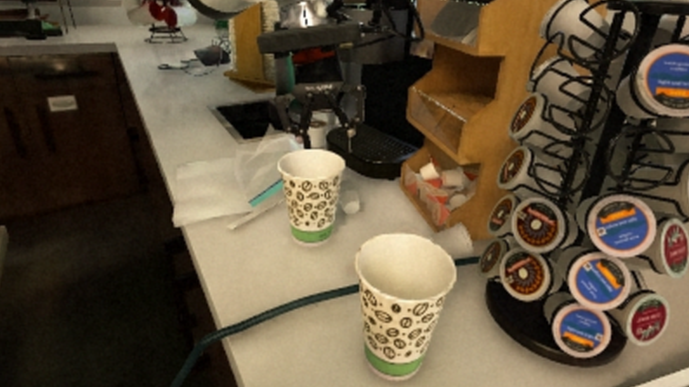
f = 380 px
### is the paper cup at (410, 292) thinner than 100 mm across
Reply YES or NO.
YES.

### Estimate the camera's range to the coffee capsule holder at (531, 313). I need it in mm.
Around 420 mm.

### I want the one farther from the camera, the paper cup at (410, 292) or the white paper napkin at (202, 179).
The white paper napkin.

